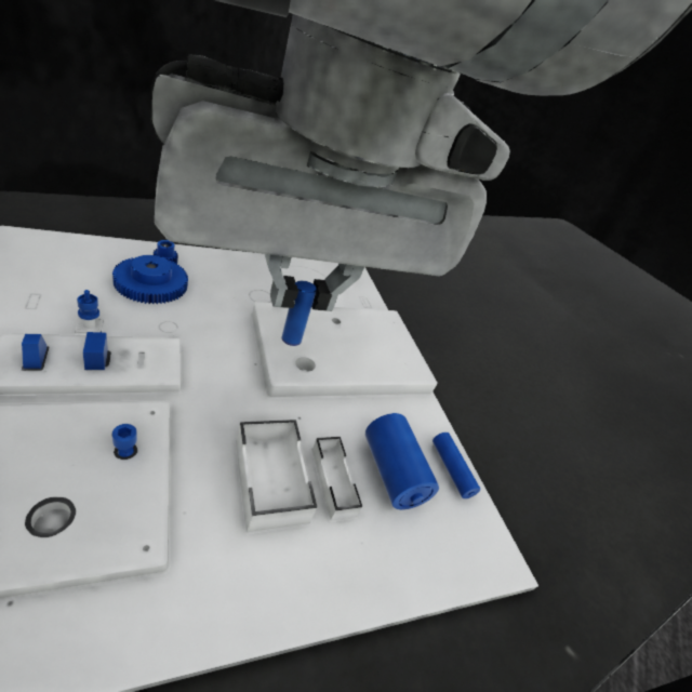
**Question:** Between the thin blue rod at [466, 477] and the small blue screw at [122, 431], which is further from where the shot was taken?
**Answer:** Farther: the thin blue rod

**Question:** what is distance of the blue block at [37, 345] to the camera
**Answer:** The blue block at [37, 345] sits about 11.1 inches away.

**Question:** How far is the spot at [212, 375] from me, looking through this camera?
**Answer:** The spot at [212, 375] sits about 13.3 inches away.

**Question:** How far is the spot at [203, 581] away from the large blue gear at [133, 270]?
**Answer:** About 10.4 inches, straight-line.

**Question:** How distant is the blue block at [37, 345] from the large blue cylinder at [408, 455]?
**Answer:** Close to 10.0 inches.

